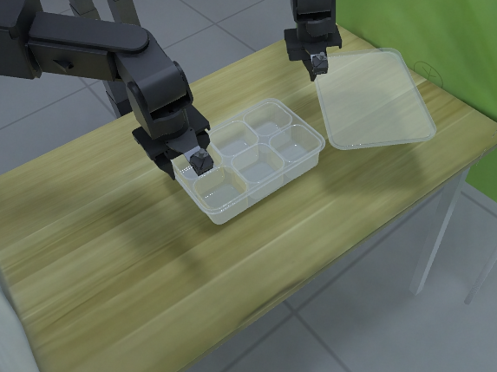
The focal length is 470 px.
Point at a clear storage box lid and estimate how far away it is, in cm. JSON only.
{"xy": [375, 92], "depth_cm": 90.8}
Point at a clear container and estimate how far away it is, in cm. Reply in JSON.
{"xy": [229, 184], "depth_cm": 93.7}
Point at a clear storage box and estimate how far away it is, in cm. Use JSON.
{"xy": [264, 190], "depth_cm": 88.6}
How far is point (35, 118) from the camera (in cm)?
226.1
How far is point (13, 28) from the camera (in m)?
0.570
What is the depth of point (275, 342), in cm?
147.2
